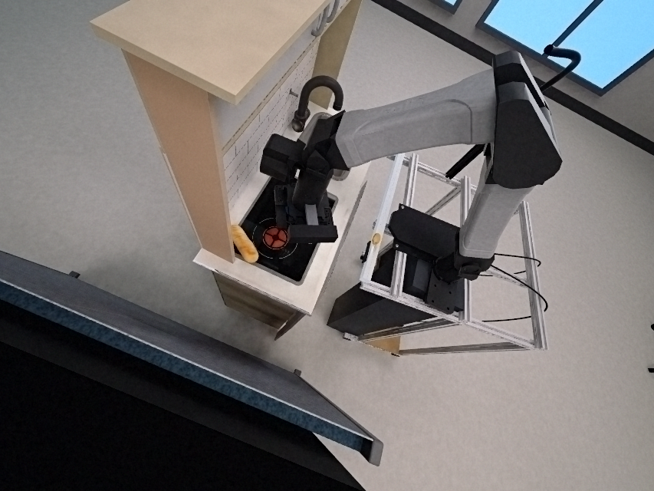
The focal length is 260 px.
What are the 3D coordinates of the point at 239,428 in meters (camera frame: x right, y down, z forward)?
(-0.112, 0.232, 0.322)

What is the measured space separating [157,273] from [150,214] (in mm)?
309

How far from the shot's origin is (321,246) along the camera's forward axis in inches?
25.26

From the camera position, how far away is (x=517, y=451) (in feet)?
4.144

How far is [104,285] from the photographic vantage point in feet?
3.446

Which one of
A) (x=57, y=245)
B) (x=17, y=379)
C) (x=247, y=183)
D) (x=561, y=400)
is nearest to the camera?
(x=17, y=379)

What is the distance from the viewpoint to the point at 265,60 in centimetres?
20.6

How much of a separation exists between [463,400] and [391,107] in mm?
1469

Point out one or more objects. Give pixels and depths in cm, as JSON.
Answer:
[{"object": "breadstick", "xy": [239, 233], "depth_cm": 56.4}]

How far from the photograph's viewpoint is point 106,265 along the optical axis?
1083mm

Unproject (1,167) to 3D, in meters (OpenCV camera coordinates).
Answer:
(-1.480, -0.354, 1.118)

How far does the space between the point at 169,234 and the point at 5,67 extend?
1310mm

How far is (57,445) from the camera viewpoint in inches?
9.17

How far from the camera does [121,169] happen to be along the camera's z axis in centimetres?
126.9

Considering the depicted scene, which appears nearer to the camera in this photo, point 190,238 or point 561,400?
point 190,238

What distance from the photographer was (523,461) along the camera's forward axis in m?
1.251

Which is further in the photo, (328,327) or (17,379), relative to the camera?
(328,327)

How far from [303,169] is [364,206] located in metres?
1.221
